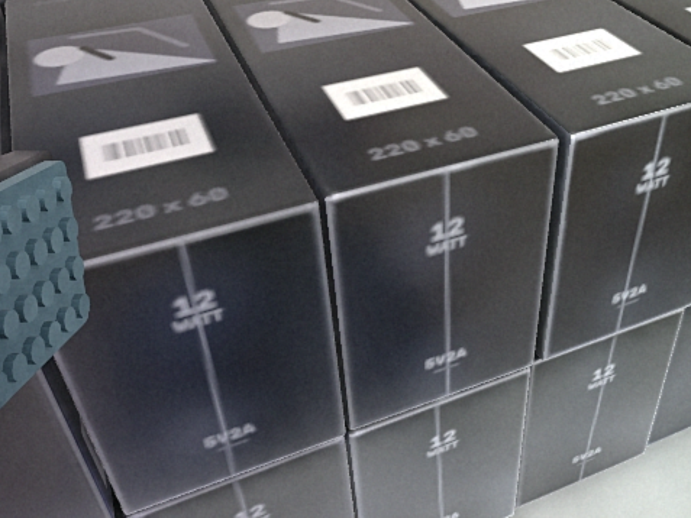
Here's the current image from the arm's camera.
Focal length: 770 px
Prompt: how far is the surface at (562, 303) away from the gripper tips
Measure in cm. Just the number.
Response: 17.2

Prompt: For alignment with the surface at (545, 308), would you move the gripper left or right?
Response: right

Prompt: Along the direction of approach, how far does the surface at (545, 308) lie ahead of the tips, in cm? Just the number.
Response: 14.5

